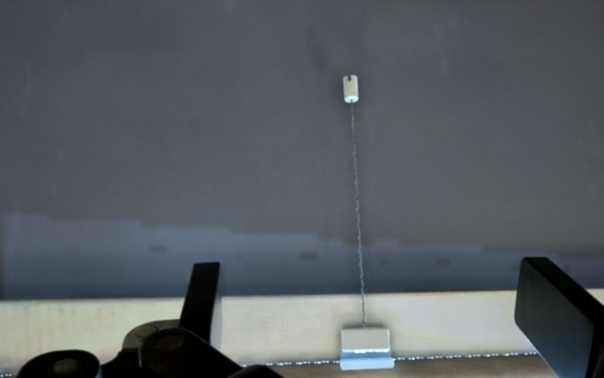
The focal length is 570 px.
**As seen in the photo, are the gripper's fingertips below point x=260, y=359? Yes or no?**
No.

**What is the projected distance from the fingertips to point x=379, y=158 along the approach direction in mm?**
It's 349 mm.

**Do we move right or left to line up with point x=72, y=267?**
From what I can see, left.

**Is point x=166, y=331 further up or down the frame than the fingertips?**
Point x=166, y=331 is further down in the frame.

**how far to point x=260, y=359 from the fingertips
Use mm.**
My estimate: 303 mm.

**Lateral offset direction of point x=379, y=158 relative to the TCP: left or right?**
Right!

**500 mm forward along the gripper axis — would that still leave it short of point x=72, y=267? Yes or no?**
No.

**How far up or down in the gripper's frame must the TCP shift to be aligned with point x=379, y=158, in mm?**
It's 57 mm down in the gripper's frame.

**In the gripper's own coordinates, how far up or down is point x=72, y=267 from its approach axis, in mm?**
It's 131 mm down.

